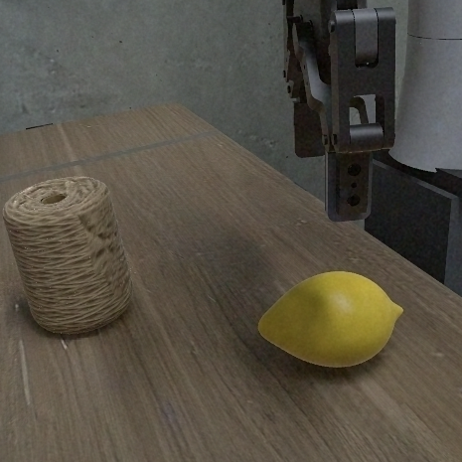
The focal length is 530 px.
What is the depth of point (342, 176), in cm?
25.2
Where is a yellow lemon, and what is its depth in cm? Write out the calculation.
Pixel: (307, 331)
Edge pixels: (286, 292), (383, 346)
Span in pixels = sqrt((383 - 286)^2 + (346 - 292)^2) = 111 px
Real span: about 6.8 cm
Distance from the camera = focal length * real span / span in pixels = 530 * 6.8 / 111 = 32.5 cm
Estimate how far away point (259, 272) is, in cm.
45.4
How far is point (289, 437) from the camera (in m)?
0.300
